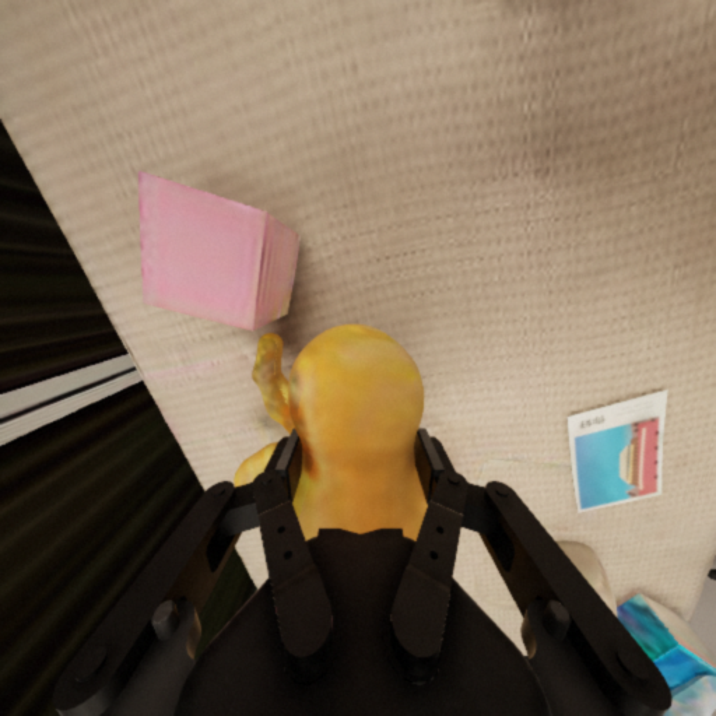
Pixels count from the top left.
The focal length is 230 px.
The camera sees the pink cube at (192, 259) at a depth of 5.4 inches.
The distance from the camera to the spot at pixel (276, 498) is 3.8 inches.
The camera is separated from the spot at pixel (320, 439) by 4.6 inches.
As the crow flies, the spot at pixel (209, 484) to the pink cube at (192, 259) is 10.7 inches.
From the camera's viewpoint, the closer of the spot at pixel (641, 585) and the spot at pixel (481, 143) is the spot at pixel (481, 143).
